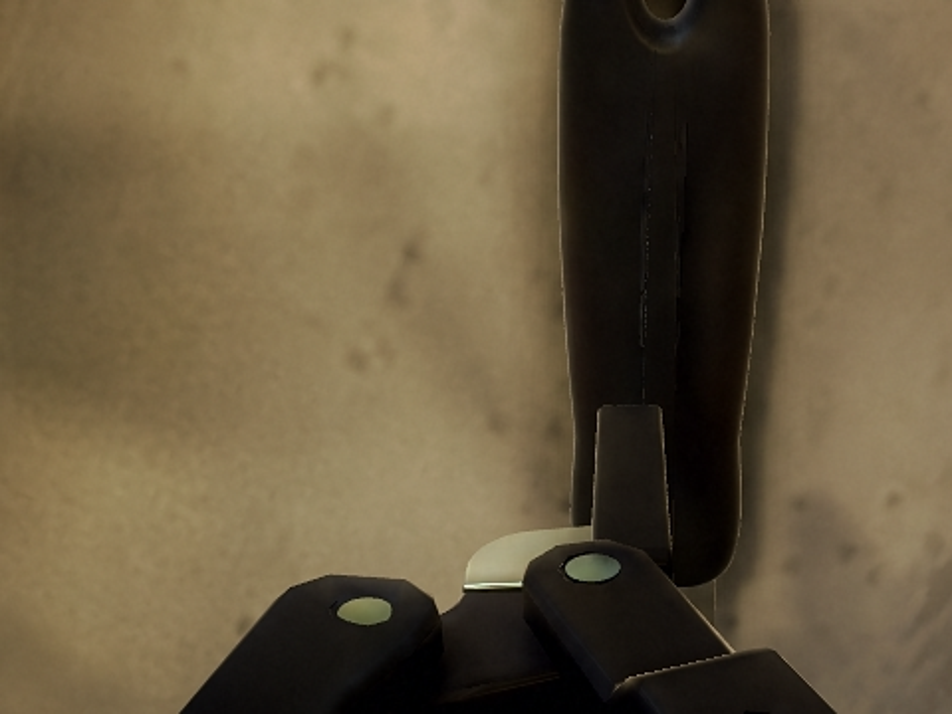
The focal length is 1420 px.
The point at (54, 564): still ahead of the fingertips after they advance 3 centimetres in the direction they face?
Yep

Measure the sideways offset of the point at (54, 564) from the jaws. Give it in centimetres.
About 13.1 centimetres left.

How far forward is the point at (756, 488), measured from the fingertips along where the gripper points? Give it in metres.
The point at (756, 488): 0.067 metres.

